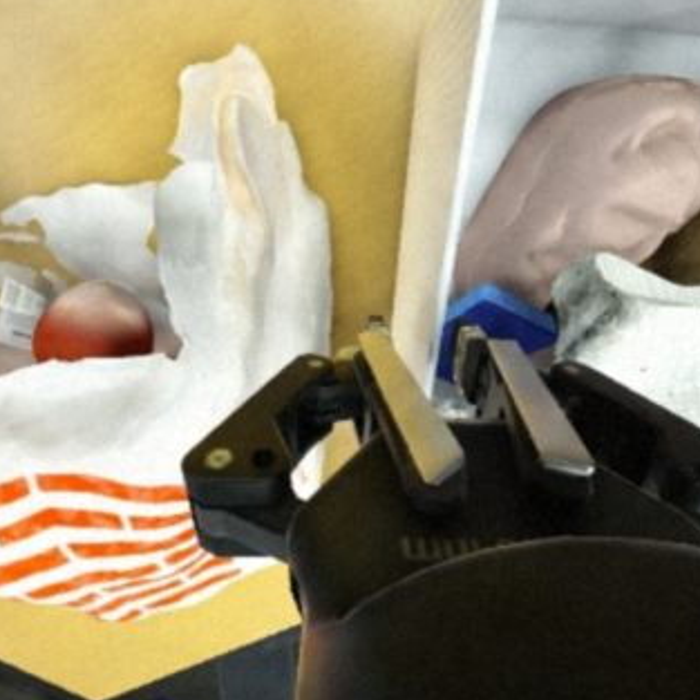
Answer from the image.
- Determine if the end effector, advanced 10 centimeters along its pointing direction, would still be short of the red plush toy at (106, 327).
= no
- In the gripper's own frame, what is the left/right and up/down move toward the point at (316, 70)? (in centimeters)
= left: 5, up: 12
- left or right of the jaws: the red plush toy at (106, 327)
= left
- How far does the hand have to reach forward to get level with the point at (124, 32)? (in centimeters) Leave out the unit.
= 14
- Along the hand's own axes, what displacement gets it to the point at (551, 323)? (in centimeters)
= right: 10, down: 3, forward: 7
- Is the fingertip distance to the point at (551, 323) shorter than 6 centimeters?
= no
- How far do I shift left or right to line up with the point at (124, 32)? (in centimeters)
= left: 17
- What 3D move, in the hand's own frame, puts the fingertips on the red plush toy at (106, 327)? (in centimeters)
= left: 19, down: 3, forward: 7
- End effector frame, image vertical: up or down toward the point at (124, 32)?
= up
